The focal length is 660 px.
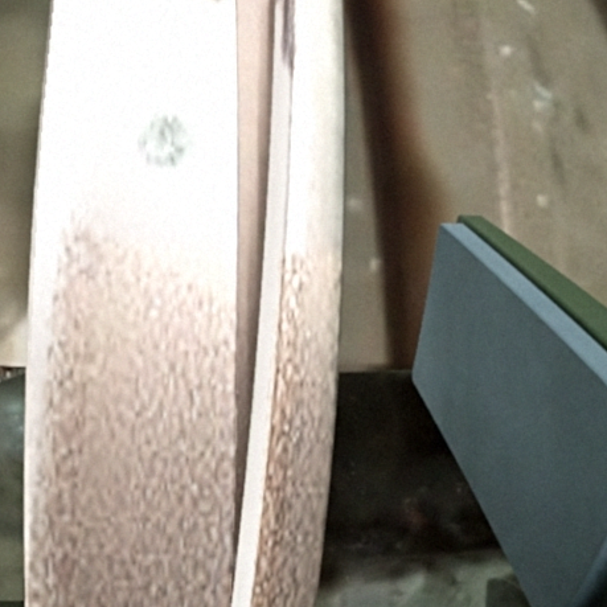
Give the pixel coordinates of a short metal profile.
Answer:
(158,195)

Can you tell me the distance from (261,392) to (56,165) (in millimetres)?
47

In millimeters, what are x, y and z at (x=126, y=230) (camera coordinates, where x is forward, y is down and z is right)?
(86, -10, -24)

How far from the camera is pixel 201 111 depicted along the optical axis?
9.2 cm

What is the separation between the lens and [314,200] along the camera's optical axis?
0.324ft

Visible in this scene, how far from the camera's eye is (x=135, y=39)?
0.296ft

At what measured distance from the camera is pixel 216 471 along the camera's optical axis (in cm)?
8.6

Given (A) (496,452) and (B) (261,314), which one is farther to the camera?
(B) (261,314)

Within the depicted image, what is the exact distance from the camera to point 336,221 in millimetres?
99

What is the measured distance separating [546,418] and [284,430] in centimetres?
4.5

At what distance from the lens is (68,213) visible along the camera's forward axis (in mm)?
84

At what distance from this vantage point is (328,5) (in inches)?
4.10

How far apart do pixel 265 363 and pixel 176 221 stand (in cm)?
2.8

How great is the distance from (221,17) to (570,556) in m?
0.086

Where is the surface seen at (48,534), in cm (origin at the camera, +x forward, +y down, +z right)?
(7.9, 3.1, -3.2)

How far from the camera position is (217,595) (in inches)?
3.32
